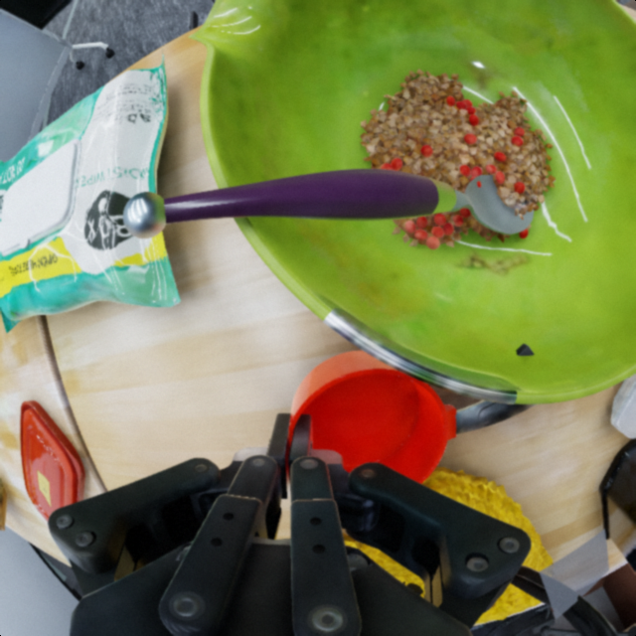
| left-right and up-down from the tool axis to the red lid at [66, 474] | left by 25 centimetres, down by 12 centimetres |
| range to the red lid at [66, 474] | 22 centimetres |
